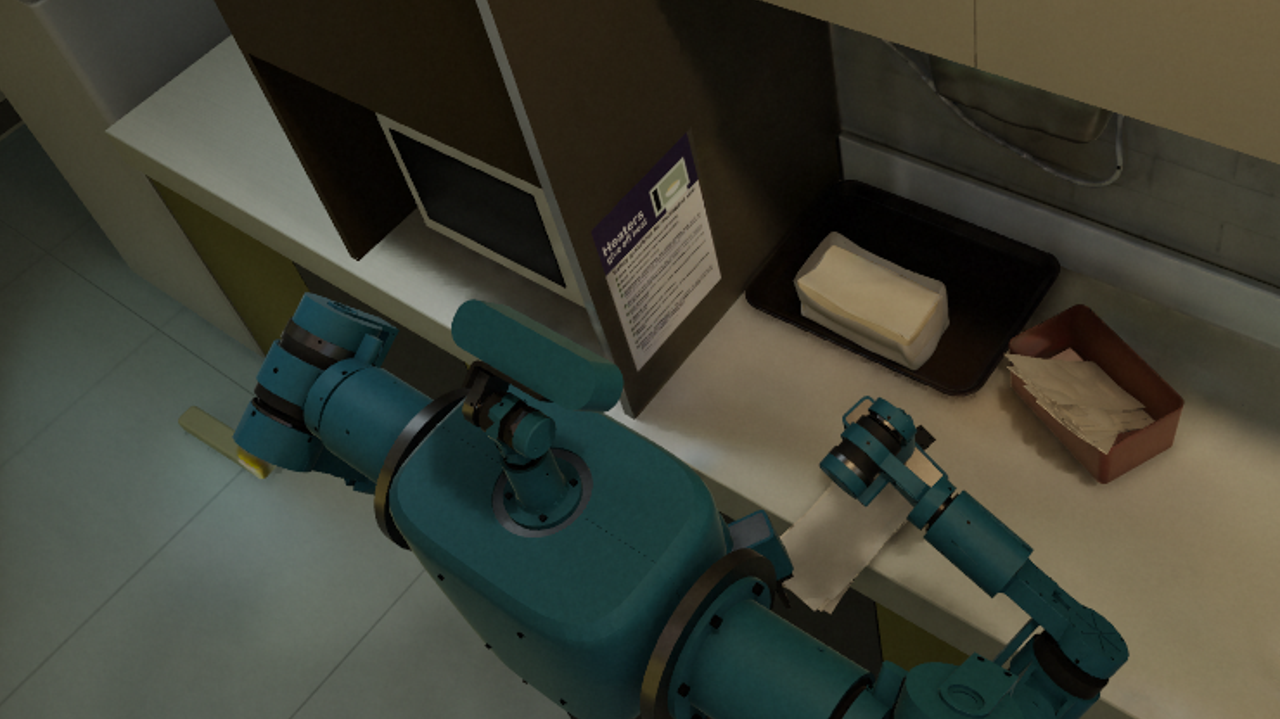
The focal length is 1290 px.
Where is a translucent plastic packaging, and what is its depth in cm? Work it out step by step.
Location: (848, 330)
Edge pixels: (802, 267), (942, 333)
Size in the image = √((942 - 802)² + (333 - 267)²) = 155 px
Physical size ≈ 23.5 cm
Distance = focal length · physical size / size in the image = 1290 · 23.5 / 155 = 195.6 cm
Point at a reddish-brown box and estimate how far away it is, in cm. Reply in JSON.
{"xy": [1137, 375], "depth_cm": 173.0}
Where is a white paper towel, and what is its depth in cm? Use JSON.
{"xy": [1097, 398], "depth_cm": 171.5}
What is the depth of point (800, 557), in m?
1.70
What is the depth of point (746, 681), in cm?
104.8
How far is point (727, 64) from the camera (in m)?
1.77
